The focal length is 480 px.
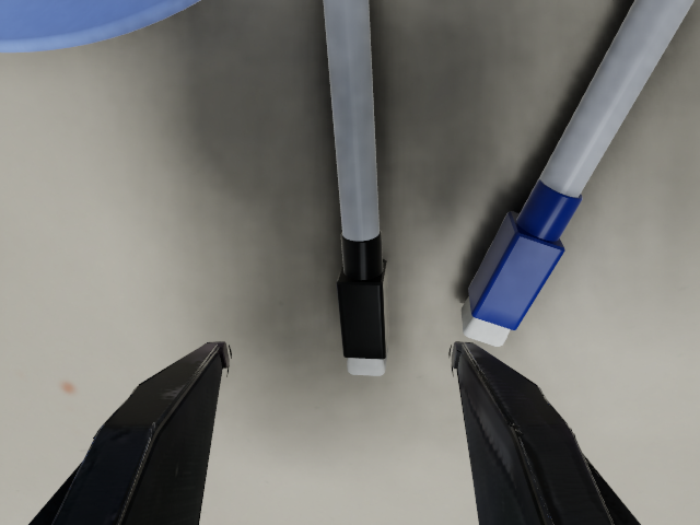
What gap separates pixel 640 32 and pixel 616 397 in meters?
0.098

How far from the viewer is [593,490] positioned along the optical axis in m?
0.055

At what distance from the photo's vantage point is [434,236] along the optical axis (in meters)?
0.119

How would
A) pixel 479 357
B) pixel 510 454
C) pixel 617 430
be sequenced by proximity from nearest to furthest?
pixel 510 454 → pixel 479 357 → pixel 617 430

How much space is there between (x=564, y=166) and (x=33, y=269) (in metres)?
0.148

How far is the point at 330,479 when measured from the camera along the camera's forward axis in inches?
6.91

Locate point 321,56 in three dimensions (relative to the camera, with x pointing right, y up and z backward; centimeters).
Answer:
(-0.6, 4.4, -10.2)

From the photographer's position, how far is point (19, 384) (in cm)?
17.4

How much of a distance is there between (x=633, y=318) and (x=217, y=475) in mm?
154

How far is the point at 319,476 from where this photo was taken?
175 millimetres

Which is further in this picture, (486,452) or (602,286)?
(602,286)

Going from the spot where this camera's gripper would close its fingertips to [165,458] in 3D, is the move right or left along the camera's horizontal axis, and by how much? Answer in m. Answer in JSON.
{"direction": "left", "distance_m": 0.023}

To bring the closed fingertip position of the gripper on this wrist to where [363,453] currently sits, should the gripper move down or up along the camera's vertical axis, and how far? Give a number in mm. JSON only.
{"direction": "down", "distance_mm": 49}

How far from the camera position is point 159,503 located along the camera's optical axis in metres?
0.063

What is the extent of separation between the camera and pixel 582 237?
0.114m

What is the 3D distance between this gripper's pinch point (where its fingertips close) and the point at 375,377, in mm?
57

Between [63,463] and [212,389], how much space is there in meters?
0.155

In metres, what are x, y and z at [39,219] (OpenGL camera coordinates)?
(-0.087, 0.012, -0.135)

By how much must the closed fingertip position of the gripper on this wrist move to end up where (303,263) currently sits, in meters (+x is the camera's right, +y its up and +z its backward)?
(-0.011, 0.017, -0.036)

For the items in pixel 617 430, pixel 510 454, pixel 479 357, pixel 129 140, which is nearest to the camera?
pixel 510 454

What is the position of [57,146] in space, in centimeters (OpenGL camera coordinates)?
(-7.4, 3.0, -12.2)

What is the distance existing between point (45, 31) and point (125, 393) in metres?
0.124

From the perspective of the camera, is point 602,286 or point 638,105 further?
point 602,286

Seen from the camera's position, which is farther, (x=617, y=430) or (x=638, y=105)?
(x=617, y=430)

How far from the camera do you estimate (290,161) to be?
11.5cm

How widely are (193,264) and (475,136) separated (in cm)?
8.2

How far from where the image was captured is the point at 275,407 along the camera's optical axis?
0.160 metres
